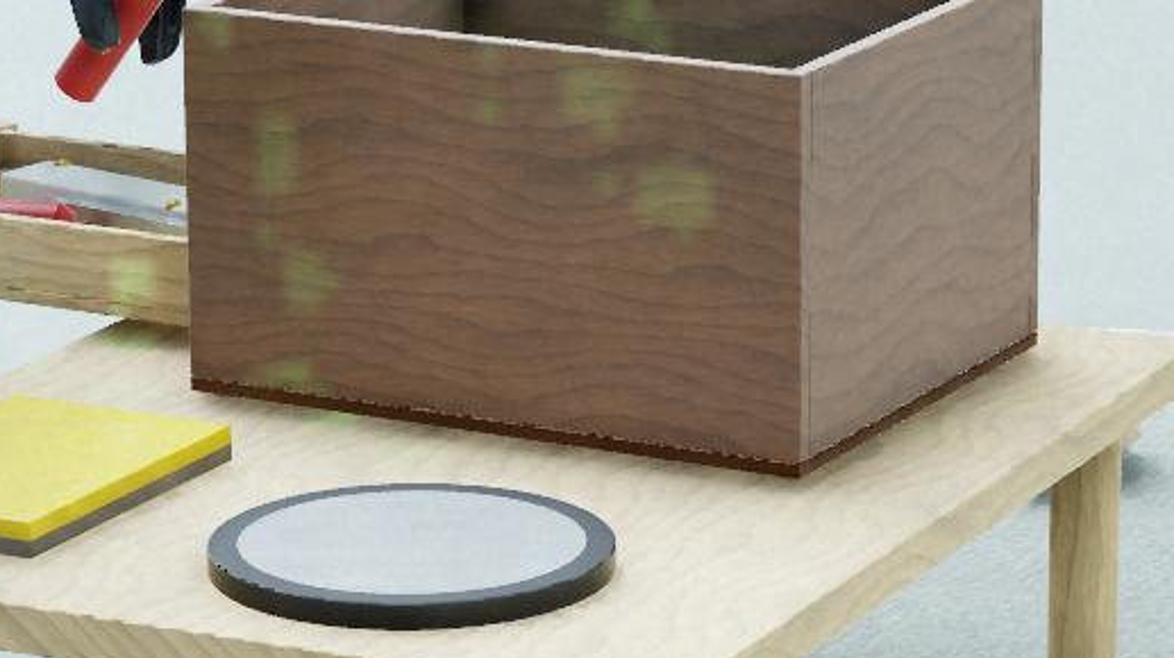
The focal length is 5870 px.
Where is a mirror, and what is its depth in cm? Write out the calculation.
Pixel: (423, 547)
Edge pixels: (206, 557), (617, 557)
Apparent size = 617 - 206 = 411 px
True size ≈ 7.2 cm
Distance = focal length · true size / apparent size = 5870 · 7.2 / 411 = 102.8 cm
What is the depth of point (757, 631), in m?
0.995
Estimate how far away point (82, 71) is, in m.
1.218
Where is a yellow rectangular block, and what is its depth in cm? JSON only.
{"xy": [37, 504], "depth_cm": 104.8}
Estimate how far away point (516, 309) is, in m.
1.098
